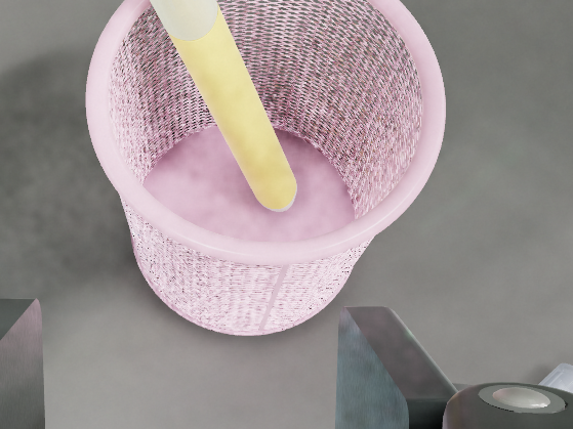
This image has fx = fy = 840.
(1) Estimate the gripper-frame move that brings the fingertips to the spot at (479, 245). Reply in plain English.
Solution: Move 10 cm right, 2 cm down and 19 cm forward.
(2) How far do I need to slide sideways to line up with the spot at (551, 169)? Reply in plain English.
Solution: Roughly 13 cm right.
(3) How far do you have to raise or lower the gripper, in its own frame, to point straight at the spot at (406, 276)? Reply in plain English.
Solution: The up/down move of the end effector in its own frame that lines it up with the spot at (406, 276) is 3 cm down.
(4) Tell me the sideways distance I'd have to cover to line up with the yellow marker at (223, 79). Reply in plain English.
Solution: Estimate: 1 cm right.
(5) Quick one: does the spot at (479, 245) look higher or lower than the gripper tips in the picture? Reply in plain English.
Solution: The spot at (479, 245) is higher in the picture.
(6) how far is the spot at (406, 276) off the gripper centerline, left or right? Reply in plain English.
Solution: Maybe 8 cm right.
